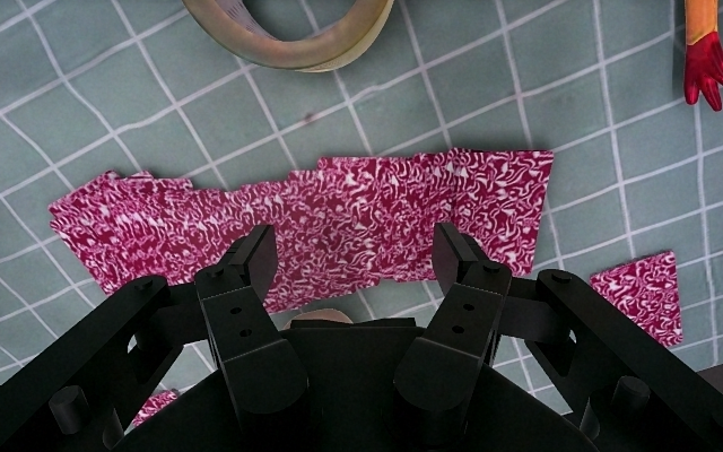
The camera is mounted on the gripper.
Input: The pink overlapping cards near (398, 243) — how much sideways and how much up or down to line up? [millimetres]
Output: right: 29 mm, down: 39 mm
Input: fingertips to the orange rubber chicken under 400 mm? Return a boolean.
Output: true
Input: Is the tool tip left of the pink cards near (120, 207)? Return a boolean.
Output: false
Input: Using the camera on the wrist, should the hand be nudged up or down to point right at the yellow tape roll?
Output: up
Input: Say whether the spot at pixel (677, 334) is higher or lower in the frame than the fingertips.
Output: lower
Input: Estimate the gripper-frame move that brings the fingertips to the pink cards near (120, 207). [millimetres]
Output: left: 155 mm, down: 13 mm, forward: 84 mm
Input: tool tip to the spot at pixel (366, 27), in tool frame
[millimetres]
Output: right: 6 mm, up: 86 mm, forward: 36 mm
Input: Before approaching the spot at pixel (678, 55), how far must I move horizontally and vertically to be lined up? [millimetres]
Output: right: 184 mm, up: 78 mm
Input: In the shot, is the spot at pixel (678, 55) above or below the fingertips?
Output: above
